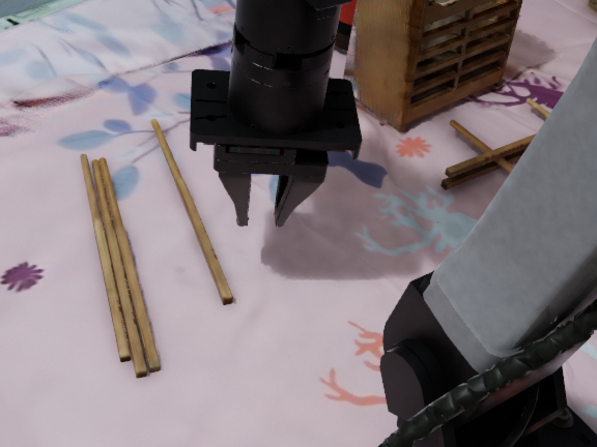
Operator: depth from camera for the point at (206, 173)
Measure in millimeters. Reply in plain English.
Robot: Seen from the camera, the point at (206, 173) lies at a depth of 689 millimeters.
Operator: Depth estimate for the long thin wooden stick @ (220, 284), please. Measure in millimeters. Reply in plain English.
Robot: The depth of the long thin wooden stick @ (220, 284) is 592 millimeters.
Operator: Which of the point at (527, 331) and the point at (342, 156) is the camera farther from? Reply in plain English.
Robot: Measured from the camera, the farther of the point at (527, 331) and the point at (342, 156) is the point at (342, 156).
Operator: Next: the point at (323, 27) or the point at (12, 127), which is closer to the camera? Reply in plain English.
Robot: Comparing how far the point at (323, 27) and the point at (12, 127) are from the camera, the nearer is the point at (323, 27).
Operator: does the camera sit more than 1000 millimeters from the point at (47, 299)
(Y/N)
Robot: N
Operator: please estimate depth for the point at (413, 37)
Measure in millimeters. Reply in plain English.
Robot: Looking through the camera, the point at (413, 37) is about 709 millimeters away.
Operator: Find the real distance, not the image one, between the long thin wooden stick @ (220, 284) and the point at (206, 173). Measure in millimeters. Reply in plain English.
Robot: The estimated distance from the point at (206, 173) to the long thin wooden stick @ (220, 284) is 128 millimeters.
